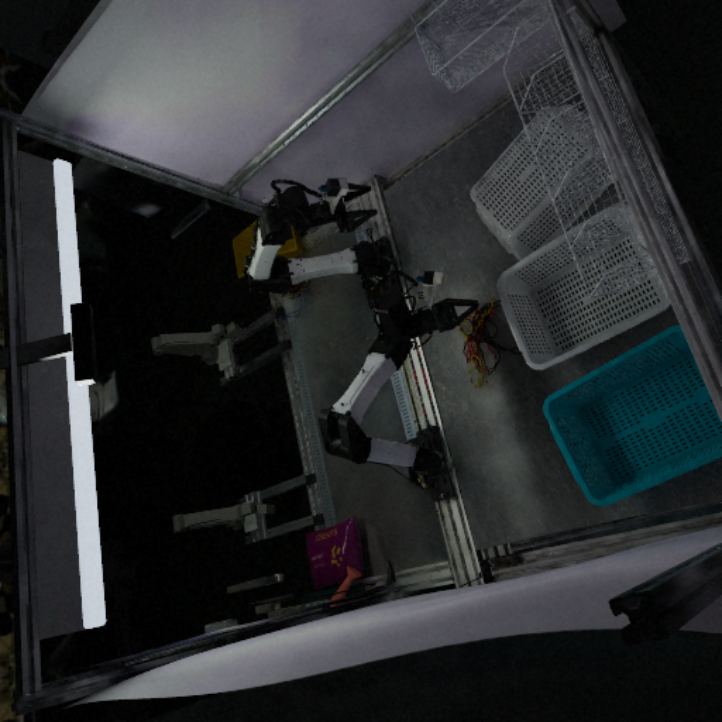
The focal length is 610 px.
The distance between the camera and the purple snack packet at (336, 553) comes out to 1.8 metres.
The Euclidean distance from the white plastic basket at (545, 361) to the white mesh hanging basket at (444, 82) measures 0.7 metres.
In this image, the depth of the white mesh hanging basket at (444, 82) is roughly 1.4 metres.
